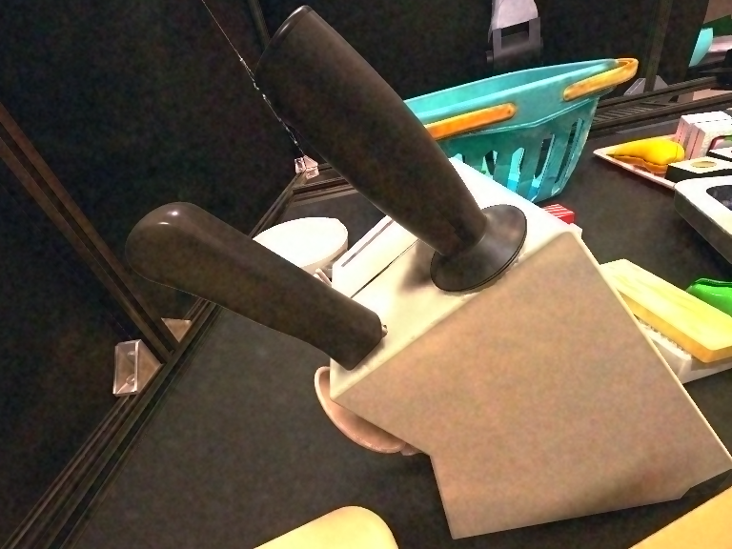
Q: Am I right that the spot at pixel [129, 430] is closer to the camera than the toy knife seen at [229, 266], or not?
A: No.
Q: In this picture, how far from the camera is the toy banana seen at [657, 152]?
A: 341 millimetres.
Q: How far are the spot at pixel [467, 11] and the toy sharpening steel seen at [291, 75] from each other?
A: 826 millimetres.
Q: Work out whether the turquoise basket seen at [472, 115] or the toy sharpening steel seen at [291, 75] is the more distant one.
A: The turquoise basket.
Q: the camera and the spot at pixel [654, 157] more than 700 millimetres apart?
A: No.
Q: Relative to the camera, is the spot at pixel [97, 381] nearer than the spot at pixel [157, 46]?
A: Yes.
